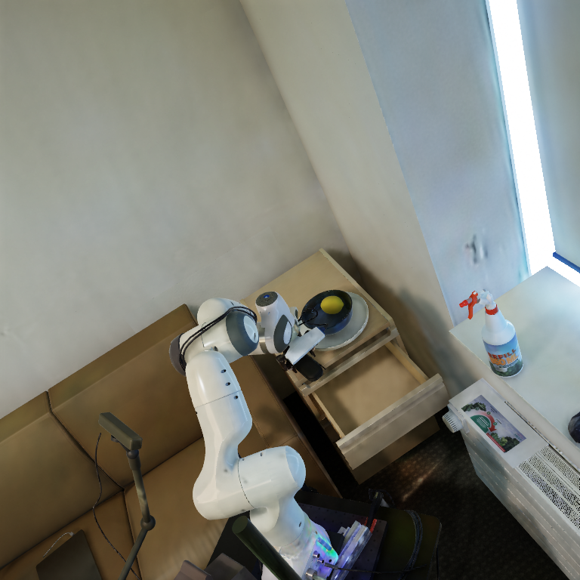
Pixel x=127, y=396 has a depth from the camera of 7.9 ft.
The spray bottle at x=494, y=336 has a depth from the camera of 5.6 ft.
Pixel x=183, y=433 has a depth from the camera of 8.3 ft.
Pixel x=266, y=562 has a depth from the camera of 3.3 ft.
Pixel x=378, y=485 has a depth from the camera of 8.5 ft.
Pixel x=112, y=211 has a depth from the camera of 7.3 ft.
